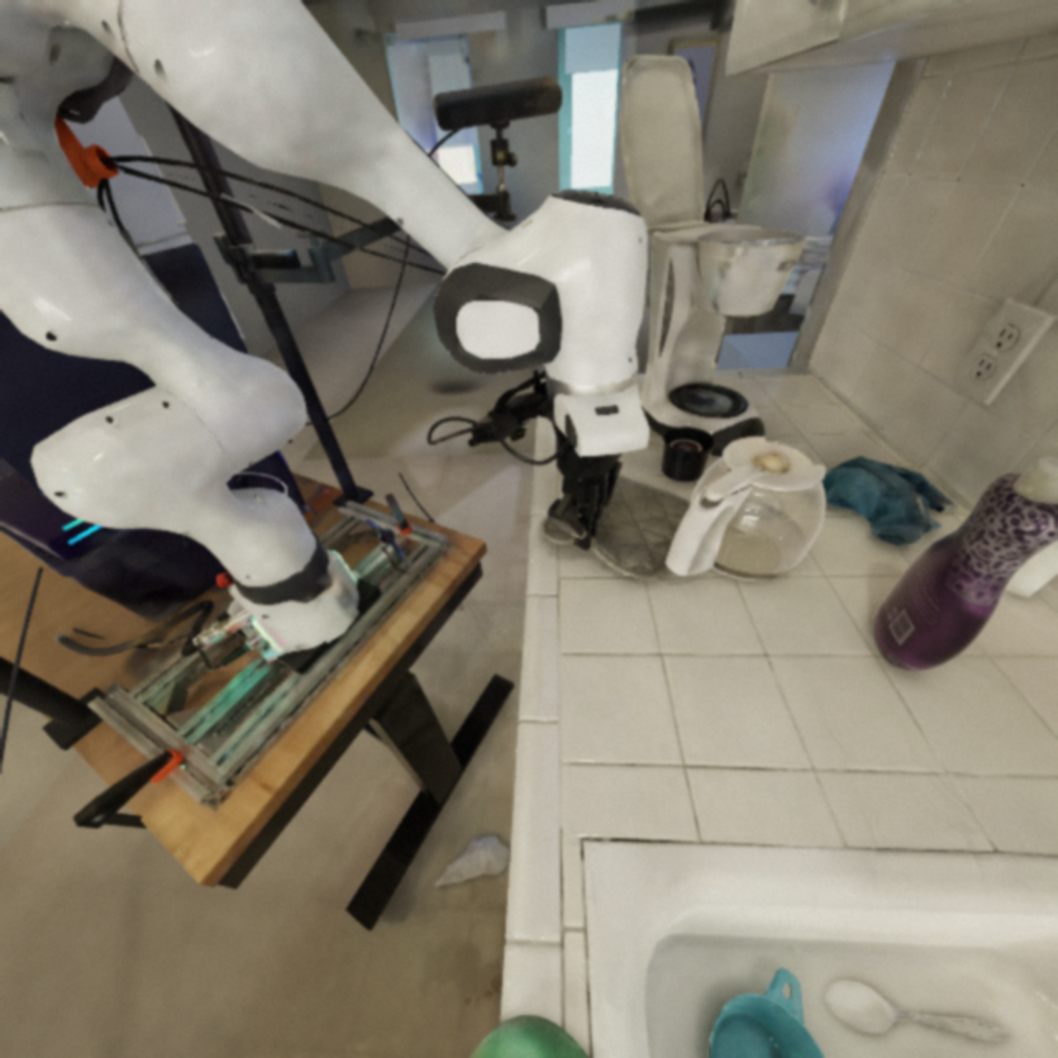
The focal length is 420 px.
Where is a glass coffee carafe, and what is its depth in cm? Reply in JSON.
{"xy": [731, 528], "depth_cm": 47.2}
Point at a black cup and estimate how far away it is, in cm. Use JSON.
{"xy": [690, 465], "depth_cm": 65.1}
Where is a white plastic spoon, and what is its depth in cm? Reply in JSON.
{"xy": [876, 1017], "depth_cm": 38.3}
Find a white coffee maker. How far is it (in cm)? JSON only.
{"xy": [743, 283], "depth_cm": 58.5}
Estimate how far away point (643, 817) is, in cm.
35.1
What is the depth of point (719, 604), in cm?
50.3
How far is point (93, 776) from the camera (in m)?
1.276
